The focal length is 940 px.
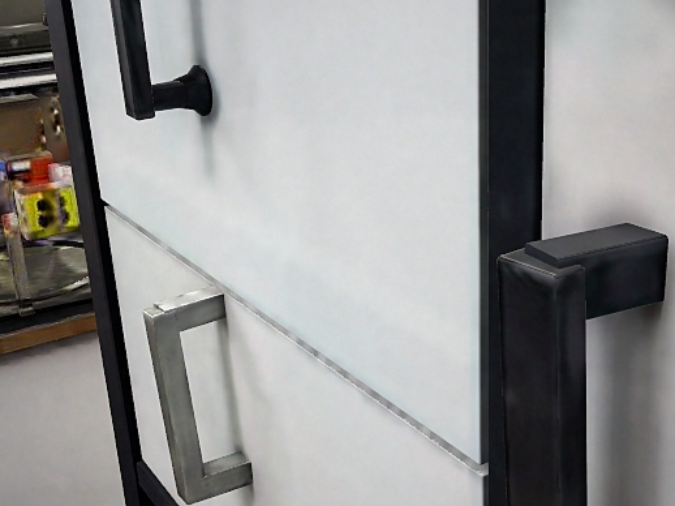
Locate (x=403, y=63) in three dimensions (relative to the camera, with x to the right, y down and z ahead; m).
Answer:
(0.017, -0.049, 0.240)

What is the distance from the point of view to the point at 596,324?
0.200 metres

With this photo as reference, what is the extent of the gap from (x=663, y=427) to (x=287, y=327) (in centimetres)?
17.2

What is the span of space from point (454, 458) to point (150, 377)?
28.8 centimetres

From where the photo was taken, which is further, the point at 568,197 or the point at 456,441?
the point at 456,441

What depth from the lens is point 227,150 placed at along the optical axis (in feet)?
1.150

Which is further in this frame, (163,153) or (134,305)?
(134,305)

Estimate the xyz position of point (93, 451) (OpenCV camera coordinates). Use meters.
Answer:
(-0.505, 0.411, 1.933)

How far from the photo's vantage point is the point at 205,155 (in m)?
0.371

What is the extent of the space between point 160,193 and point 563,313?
28.8 cm

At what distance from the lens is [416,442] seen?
0.280 metres

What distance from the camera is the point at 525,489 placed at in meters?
0.190

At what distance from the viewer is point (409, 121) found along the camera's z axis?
243mm

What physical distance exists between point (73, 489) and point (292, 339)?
1.737 m

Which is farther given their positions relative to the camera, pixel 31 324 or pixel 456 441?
pixel 31 324

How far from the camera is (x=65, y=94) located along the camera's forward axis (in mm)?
517

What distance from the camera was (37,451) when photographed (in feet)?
6.129
